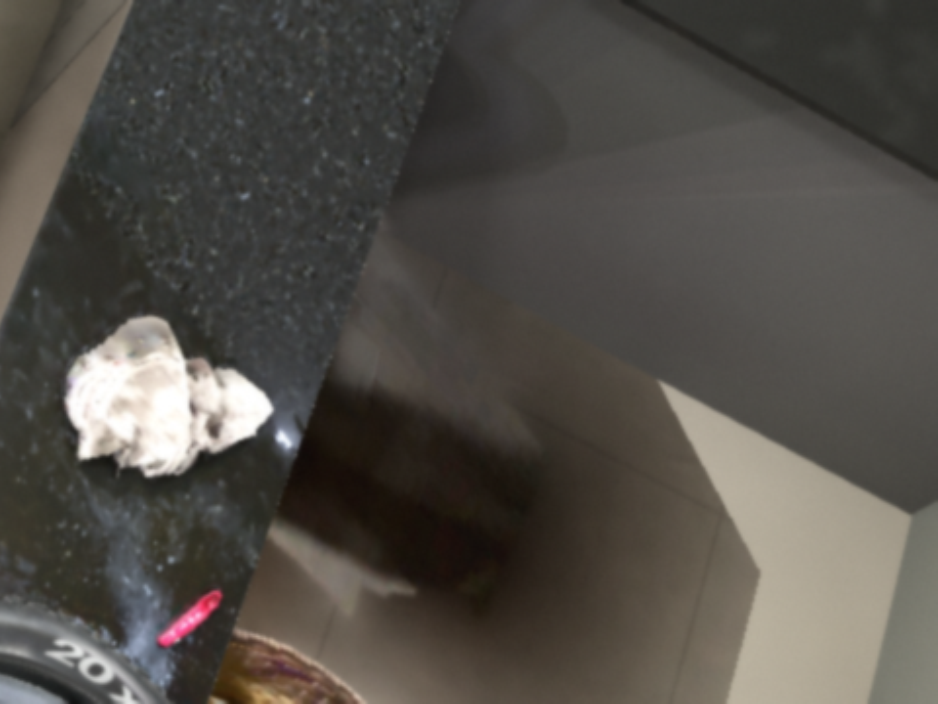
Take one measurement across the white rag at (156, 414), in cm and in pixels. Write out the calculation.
Physical size ≈ 19.6 cm
Opposite edges: (76, 359), (210, 452)
Size in pixels = √((210 - 76)² + (452 - 359)²) = 163 px
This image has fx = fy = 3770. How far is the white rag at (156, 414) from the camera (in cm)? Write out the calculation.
Depth = focal length · physical size / size in pixels = 3770 · 19.6 / 163 = 453.3 cm
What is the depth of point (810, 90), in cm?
535.2
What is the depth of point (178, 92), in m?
4.72
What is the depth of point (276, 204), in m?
4.73
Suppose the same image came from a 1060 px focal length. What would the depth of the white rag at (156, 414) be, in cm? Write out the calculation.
Depth = focal length · physical size / size in pixels = 1060 · 19.6 / 163 = 127.5 cm
